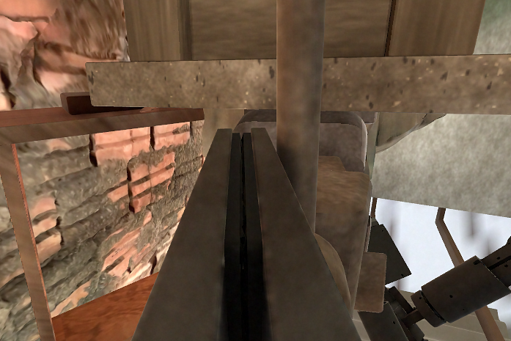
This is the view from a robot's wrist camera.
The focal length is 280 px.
Operator: Side offset from my fingertips to pixel column 380, row 265, in millimetres? Return JSON. Count right as positive.
Robot: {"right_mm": 70}
Operator: What three-part shift, in the hand's frame, reaches pixel column 347, row 40, in millimetres? Return JSON. Positive means right and up and forward.
Robot: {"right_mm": 74, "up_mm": 29, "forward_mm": 143}
Operator: Say whether pixel column 417, row 104 is less than 60 millimeters from the pincer tips. Return JSON.
Robot: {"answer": false}
Operator: How far does the arm still need to advance before the fingertips are even with pixel column 380, row 265, in millimetres? Return JSON.
Robot: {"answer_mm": 35}
